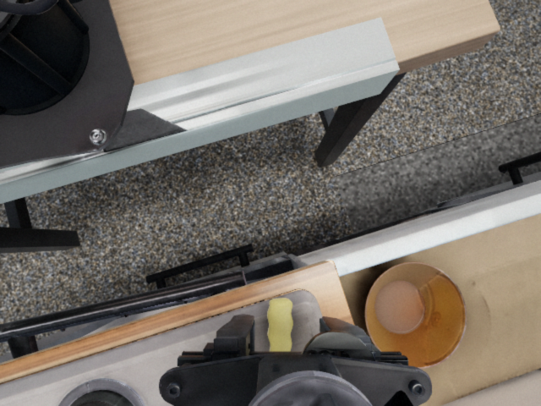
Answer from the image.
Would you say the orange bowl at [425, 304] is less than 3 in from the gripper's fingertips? no
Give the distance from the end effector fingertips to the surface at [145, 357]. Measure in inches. 3.5 in
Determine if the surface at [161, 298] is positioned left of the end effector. yes
